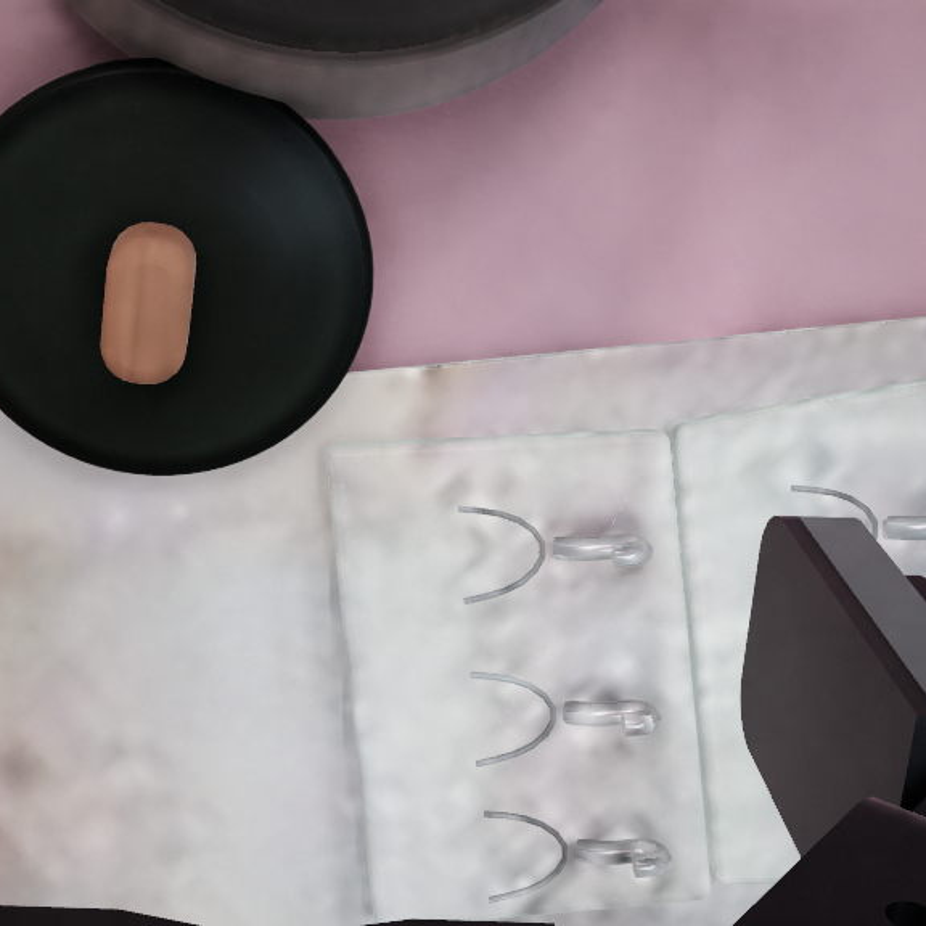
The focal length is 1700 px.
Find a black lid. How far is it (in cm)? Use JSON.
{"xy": [147, 245], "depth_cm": 21.6}
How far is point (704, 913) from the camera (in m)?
0.27
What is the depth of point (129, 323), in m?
0.22
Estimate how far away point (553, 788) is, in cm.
25.6
